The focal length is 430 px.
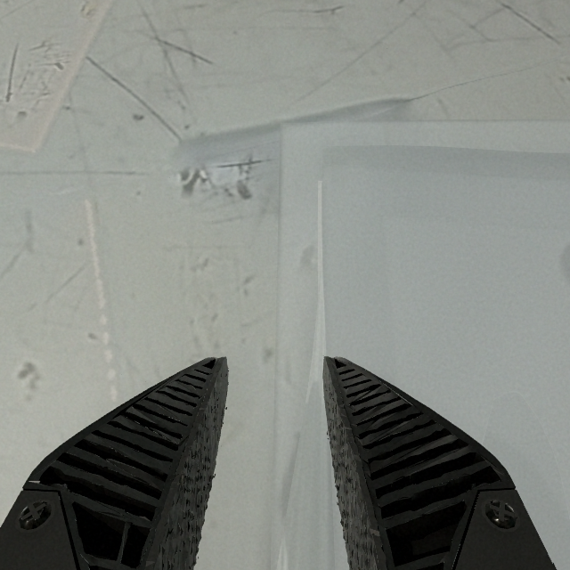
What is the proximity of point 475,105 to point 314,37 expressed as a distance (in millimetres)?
98

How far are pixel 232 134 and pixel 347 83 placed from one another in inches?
2.80

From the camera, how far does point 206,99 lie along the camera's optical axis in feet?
0.76

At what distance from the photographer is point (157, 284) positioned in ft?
0.63

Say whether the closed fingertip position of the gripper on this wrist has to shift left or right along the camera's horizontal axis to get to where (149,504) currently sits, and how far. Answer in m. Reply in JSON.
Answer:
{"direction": "left", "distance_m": 0.020}

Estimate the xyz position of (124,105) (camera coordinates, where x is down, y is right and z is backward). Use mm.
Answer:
(-96, -86, -230)

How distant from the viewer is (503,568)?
0.202 ft

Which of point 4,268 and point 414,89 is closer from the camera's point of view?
point 4,268

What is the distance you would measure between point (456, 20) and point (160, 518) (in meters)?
0.29

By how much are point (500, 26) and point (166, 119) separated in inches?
7.91

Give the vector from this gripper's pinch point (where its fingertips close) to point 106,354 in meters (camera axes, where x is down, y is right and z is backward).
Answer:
(0.006, -0.072, -0.058)

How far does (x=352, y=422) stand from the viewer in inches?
3.48

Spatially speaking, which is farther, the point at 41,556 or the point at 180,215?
the point at 180,215

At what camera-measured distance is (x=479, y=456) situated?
8.0 cm

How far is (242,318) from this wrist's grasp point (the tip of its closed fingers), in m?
0.07

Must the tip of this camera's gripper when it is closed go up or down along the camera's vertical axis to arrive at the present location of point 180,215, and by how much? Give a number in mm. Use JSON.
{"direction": "up", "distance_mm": 56}

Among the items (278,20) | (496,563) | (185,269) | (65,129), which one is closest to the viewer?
(496,563)

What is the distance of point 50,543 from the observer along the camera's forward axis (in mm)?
65

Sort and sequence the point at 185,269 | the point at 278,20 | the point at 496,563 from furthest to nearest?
the point at 278,20 → the point at 185,269 → the point at 496,563

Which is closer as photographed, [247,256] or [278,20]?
[247,256]

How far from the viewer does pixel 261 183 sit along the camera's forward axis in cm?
21.2

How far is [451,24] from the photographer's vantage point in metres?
0.25

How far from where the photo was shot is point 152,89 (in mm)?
234

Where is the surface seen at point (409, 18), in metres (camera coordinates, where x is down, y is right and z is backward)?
(-0.157, 0.073, -0.254)

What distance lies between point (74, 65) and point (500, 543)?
28.2 centimetres

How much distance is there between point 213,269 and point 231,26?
0.15 meters

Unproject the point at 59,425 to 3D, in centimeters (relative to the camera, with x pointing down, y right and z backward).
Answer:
(5.5, -8.9, -17.0)
